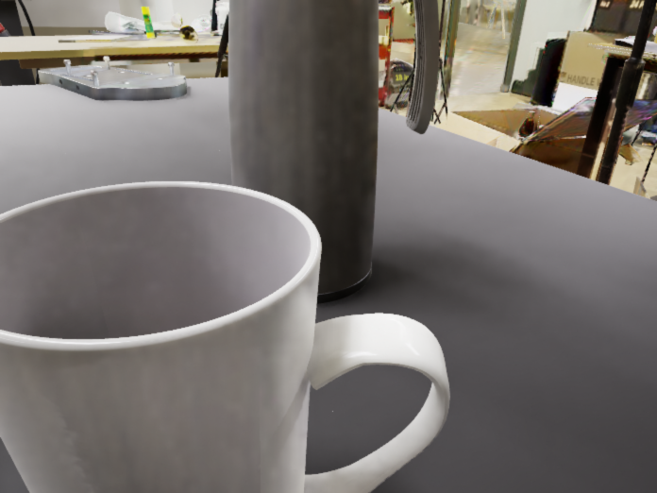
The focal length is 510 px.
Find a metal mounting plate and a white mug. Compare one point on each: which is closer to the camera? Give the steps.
Metal mounting plate: pixel (128, 85), depth ~ 84.6 cm
White mug: pixel (115, 287), depth ~ 16.2 cm
Compare the depths: 16.2 < 84.6
Answer: white mug
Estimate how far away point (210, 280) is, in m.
0.17
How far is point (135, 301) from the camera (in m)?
0.17
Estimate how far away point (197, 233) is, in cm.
16.4
